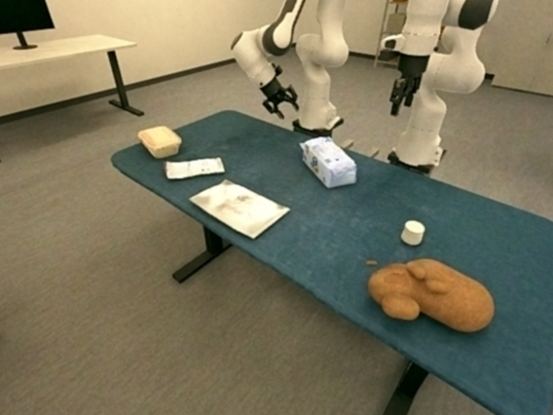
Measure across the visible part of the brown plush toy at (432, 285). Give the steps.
Actual size ≈ 11.8 cm
Endpoints: (427, 314), (438, 261)
Size in the image = √((438 - 427)² + (314 - 261)²) = 54 px
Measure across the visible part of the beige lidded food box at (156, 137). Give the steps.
Actual size ≈ 13.6 cm
Endpoints: (143, 141), (175, 133)
Size in the image = √((175 - 143)² + (141 - 133)²) = 33 px
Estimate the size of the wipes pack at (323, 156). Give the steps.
Actual size ≈ 23.7 cm
Endpoints: (308, 141), (350, 184)
Size in the image = √((350 - 308)² + (184 - 141)²) = 60 px
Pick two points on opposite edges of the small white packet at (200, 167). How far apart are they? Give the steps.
Actual size ≈ 21.6 cm
Endpoints: (164, 170), (222, 166)
Size in the image = √((222 - 164)² + (170 - 166)²) = 58 px
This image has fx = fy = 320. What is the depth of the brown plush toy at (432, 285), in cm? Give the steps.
Depth = focal length · actual size / size in the image = 320 · 11.8 / 54 = 69.9 cm
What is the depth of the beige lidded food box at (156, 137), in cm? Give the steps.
Depth = focal length · actual size / size in the image = 320 · 13.6 / 33 = 131.9 cm
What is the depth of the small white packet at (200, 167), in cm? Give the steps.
Depth = focal length · actual size / size in the image = 320 · 21.6 / 58 = 119.2 cm
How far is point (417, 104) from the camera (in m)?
1.149
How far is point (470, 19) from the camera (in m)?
0.755
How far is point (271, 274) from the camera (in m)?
1.764
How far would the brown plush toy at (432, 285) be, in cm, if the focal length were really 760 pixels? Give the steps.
Depth = focal length · actual size / size in the image = 760 · 11.8 / 54 = 166.1 cm
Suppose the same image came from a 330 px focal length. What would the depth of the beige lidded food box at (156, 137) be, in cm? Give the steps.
Depth = focal length · actual size / size in the image = 330 · 13.6 / 33 = 136.0 cm
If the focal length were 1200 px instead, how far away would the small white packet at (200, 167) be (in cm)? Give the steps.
Depth = focal length · actual size / size in the image = 1200 · 21.6 / 58 = 446.9 cm
